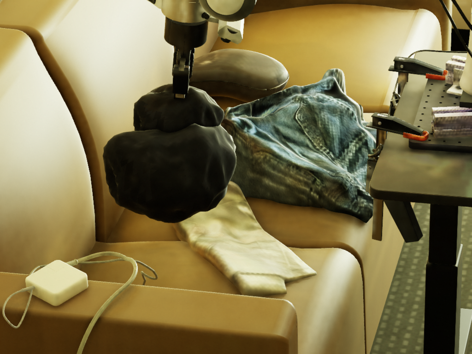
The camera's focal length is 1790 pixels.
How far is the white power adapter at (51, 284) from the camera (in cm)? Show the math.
True size ≈ 7.9 cm
Endpoints: (35, 295), (77, 269)
Size in pixels = √((77 − 35)² + (295 − 269)²) = 49 px
Distance = focal length × true size ÷ size in pixels = 1790 × 7.9 ÷ 49 = 288.6 cm
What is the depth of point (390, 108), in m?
3.398
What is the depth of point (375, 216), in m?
3.246
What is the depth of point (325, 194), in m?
3.480
